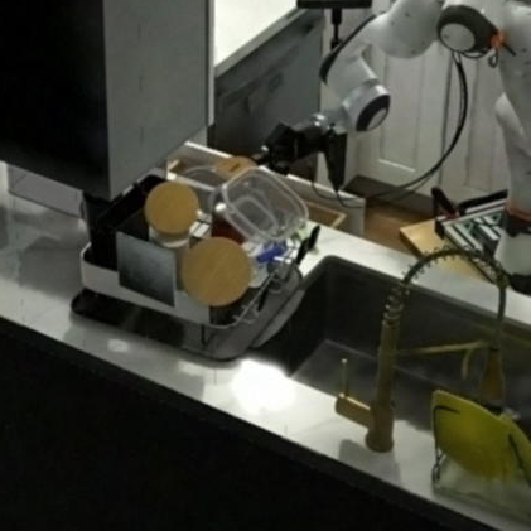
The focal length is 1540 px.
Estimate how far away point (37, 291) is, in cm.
311.7
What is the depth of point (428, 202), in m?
4.956
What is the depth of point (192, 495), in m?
2.981
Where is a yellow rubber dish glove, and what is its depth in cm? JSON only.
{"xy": [459, 439], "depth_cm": 255.5}
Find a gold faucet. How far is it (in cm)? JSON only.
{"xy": [384, 425], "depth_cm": 265.8}
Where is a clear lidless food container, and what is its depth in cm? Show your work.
Location: (273, 201)
Opposite edges: (232, 178), (289, 236)
Span in pixels = √((289 - 232)² + (236 - 178)²) = 81 px
Physical span ≈ 16.1 cm
Distance = focal length × physical span / span in pixels = 1540 × 16.1 / 81 = 306.1 cm
